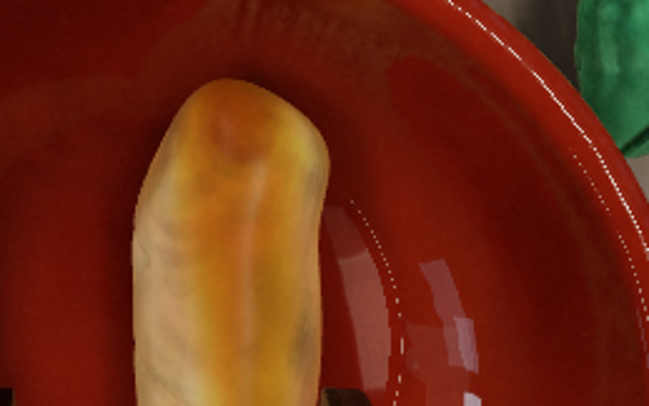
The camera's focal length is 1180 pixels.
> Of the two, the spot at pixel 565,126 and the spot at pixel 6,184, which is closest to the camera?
the spot at pixel 565,126
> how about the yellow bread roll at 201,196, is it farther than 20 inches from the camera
nope
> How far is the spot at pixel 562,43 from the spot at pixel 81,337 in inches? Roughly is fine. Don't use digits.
four inches
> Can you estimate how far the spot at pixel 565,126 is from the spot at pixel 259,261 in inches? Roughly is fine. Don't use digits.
two inches
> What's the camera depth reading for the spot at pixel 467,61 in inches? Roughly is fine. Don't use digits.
seven inches
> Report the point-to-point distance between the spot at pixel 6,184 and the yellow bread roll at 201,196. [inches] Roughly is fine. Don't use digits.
two inches
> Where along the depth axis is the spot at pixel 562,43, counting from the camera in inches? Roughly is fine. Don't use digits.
nine inches
